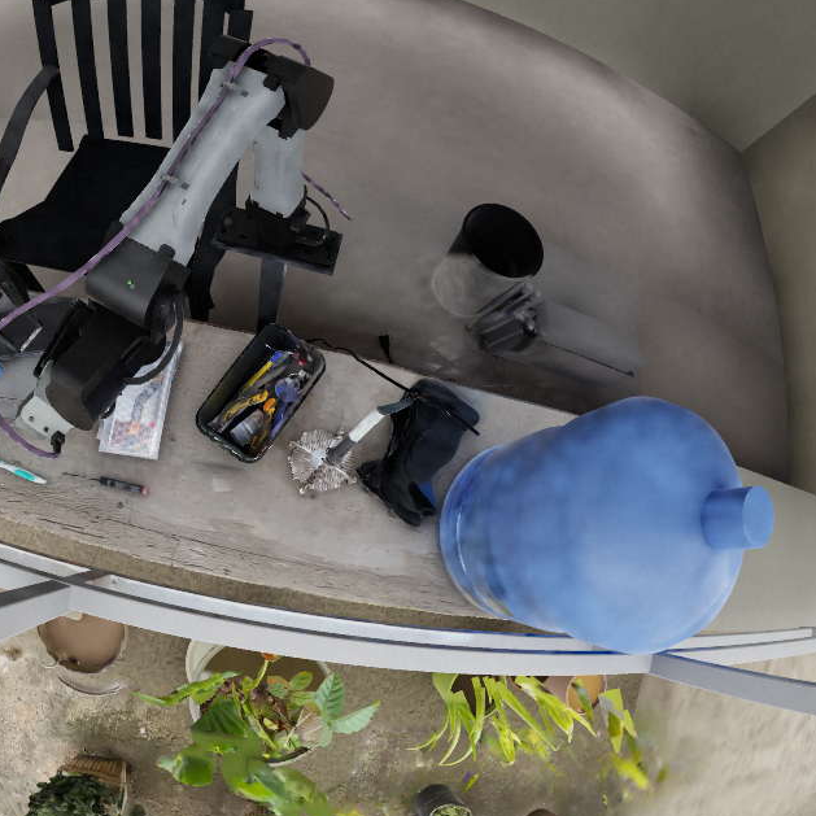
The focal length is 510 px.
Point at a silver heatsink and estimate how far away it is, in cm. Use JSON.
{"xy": [304, 462], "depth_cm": 72.7}
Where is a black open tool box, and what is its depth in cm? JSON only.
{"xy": [273, 337], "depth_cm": 77.5}
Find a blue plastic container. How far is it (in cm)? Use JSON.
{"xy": [662, 496], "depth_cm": 40.7}
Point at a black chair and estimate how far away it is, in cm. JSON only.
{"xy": [104, 162], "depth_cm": 99.5}
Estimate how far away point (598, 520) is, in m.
0.427
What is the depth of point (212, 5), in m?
0.688
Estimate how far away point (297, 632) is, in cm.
45.9
